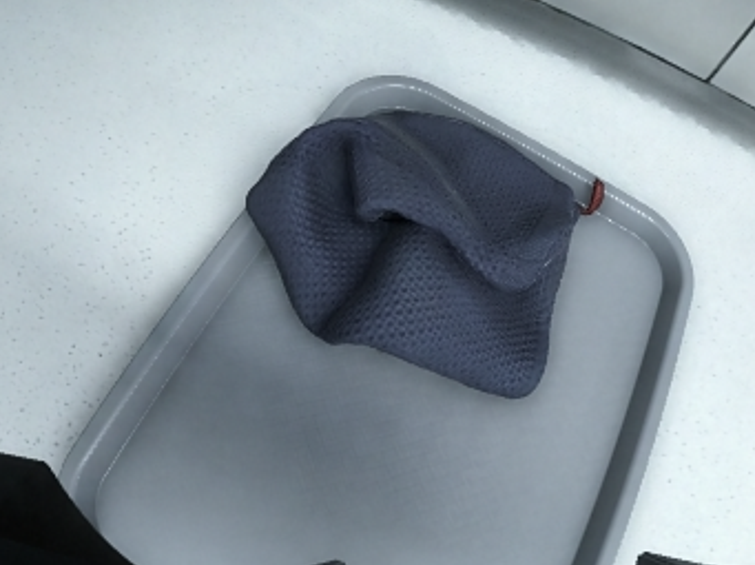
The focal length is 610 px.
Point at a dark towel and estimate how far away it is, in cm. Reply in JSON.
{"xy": [430, 233], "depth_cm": 36.9}
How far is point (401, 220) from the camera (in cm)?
39.3
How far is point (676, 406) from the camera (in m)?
0.409
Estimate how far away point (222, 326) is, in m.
0.350
